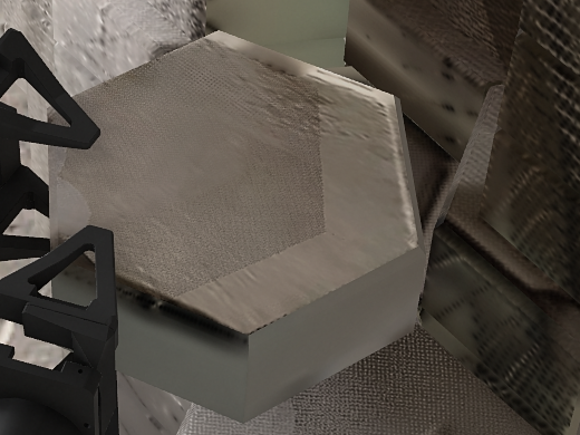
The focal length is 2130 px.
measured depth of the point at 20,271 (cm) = 106.6
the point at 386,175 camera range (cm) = 115.4
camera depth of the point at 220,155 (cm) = 115.6
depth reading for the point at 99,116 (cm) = 116.9
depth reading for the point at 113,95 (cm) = 118.0
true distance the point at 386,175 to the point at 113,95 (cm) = 15.9
